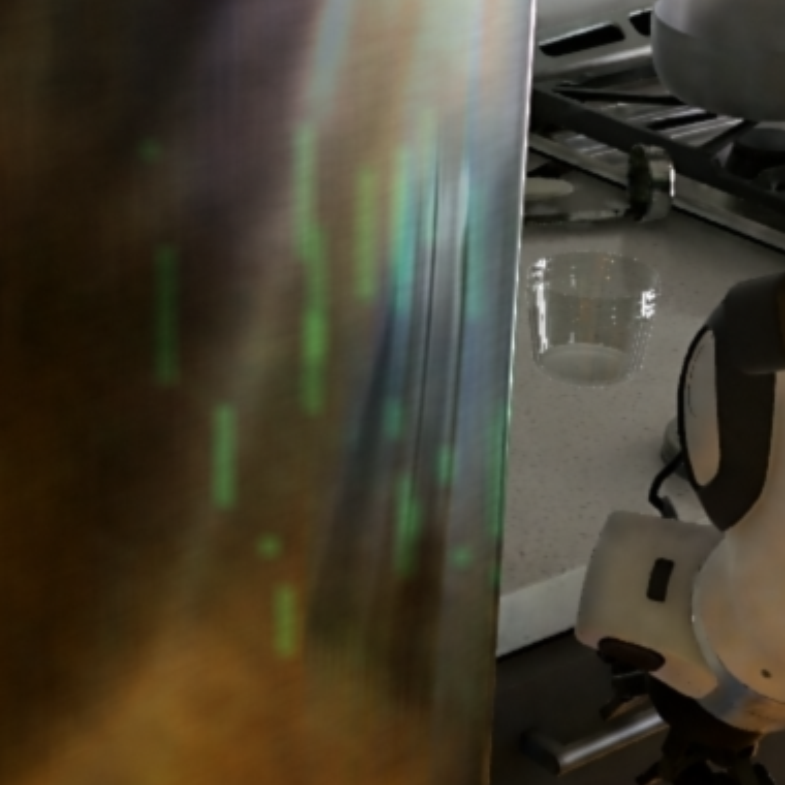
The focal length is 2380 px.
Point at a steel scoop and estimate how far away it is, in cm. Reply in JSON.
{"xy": [643, 193], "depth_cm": 177.2}
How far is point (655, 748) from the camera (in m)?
1.353
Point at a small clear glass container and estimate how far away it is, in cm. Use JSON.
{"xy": [589, 341], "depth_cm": 146.2}
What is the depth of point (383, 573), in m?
0.862
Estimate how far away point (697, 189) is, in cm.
190.9
